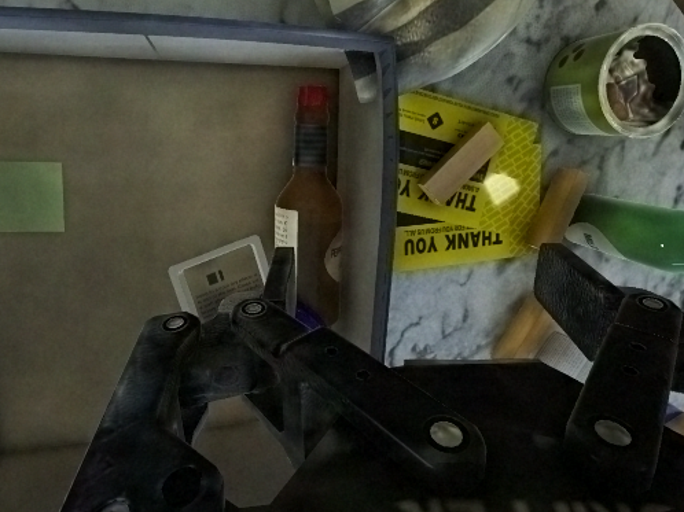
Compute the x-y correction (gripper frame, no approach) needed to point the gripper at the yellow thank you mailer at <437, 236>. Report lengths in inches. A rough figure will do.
right: 3; down: 3
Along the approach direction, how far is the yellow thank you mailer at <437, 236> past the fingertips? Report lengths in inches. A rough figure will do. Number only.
8
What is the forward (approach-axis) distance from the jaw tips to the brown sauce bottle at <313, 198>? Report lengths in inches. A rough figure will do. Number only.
5
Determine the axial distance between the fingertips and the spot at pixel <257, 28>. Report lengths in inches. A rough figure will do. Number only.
3
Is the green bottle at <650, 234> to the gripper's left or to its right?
right
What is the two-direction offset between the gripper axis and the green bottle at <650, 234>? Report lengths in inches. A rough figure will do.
right: 8; down: 2
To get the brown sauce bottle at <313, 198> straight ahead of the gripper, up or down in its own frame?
down
